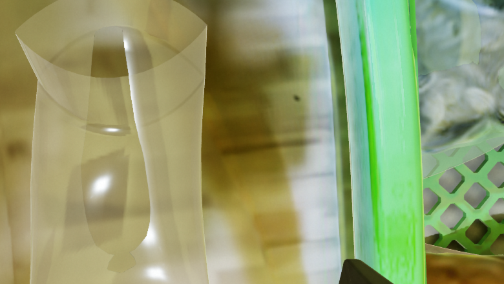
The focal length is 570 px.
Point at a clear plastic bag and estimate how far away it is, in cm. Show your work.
Pixel: (96, 248)
Opposite edges: (31, 158), (200, 153)
Size in the image = √((200 - 31)² + (158 - 153)²) = 169 px
True size ≈ 8.7 cm
Depth = focal length · true size / size in the image = 570 · 8.7 / 169 = 29.3 cm
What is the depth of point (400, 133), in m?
0.280
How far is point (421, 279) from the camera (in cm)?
28.5
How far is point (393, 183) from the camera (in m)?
0.280
